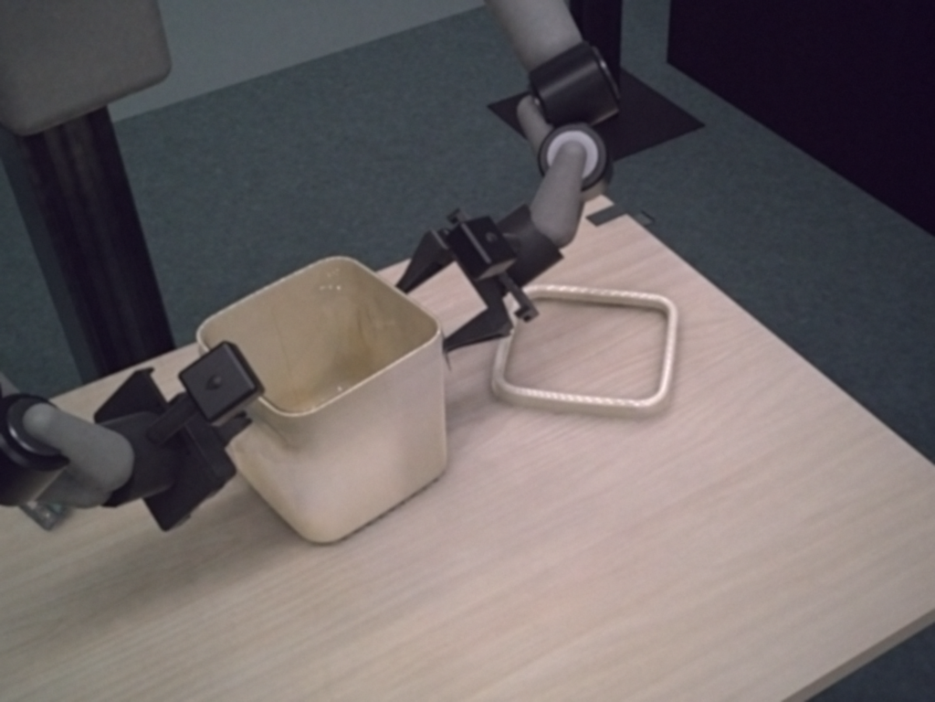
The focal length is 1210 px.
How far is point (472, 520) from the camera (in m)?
0.988
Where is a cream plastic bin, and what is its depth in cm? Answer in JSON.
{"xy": [414, 442], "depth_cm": 97.0}
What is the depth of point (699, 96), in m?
2.654
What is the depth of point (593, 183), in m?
0.962
